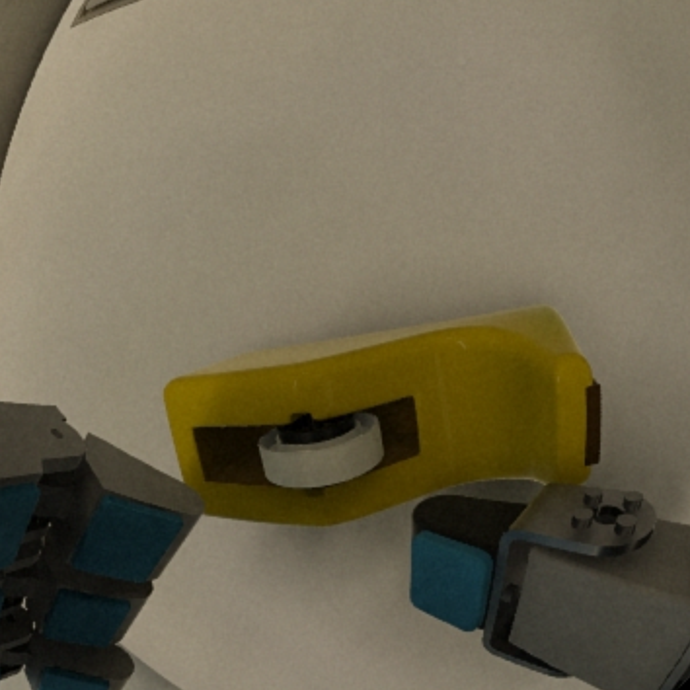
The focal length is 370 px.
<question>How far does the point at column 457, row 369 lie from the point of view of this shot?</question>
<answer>0.121 m</answer>
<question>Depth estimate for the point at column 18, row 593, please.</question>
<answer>0.048 m</answer>
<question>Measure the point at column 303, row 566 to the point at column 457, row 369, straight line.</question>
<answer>0.154 m</answer>
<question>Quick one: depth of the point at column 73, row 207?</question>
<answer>0.214 m</answer>
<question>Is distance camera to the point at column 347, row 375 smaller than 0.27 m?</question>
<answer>Yes</answer>
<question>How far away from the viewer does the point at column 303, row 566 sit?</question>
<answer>0.191 m</answer>
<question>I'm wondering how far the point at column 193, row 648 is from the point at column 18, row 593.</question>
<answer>0.300 m</answer>
